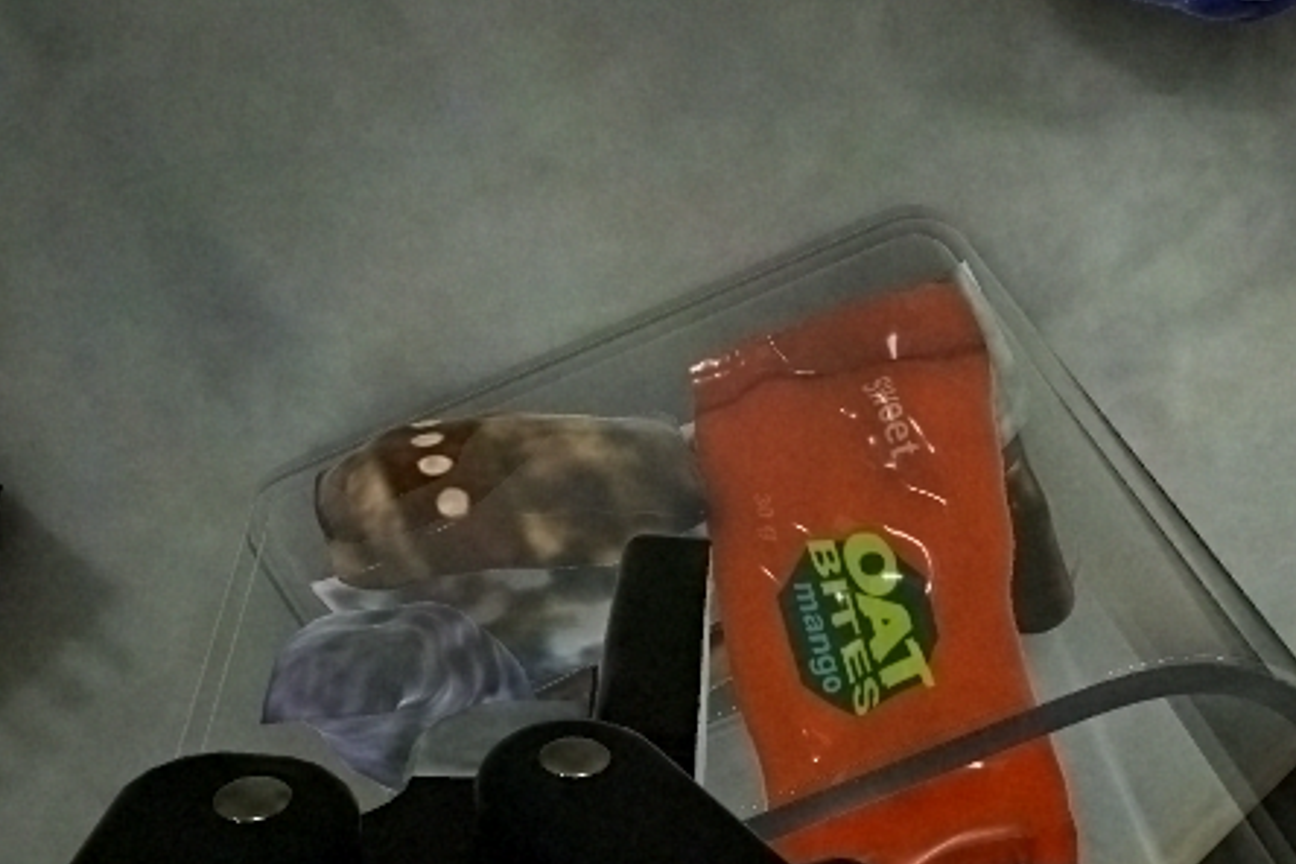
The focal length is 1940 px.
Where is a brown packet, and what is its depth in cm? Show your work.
Location: (407, 465)
Endpoints: (341, 490), (478, 422)
Apparent span = sqrt((478 - 341)^2 + (490 - 422)^2) = 153 px
True span: about 2.6 cm
Depth = focal length * true span / apparent span = 1940 * 2.6 / 153 = 33.0 cm
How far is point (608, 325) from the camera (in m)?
0.34
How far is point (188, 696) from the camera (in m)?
0.37
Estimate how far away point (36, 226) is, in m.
0.32
